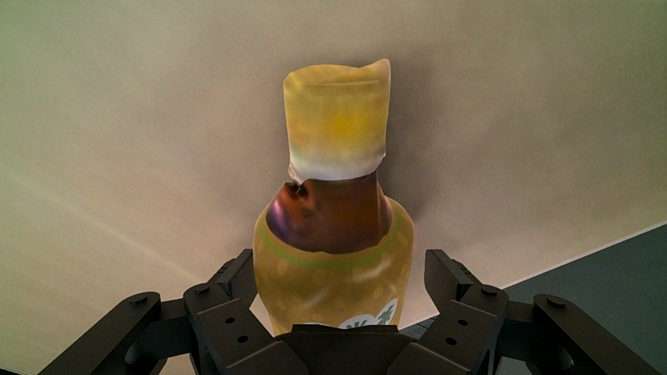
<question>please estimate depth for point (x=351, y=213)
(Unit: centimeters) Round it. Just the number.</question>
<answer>9</answer>
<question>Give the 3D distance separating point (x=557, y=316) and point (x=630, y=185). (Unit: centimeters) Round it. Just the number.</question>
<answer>11</answer>
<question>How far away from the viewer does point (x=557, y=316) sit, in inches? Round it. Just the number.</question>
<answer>3</answer>
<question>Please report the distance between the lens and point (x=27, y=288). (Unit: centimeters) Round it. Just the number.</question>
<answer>19</answer>
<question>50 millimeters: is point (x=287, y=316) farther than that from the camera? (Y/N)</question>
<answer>Y</answer>
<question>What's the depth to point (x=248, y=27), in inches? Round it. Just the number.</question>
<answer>4</answer>
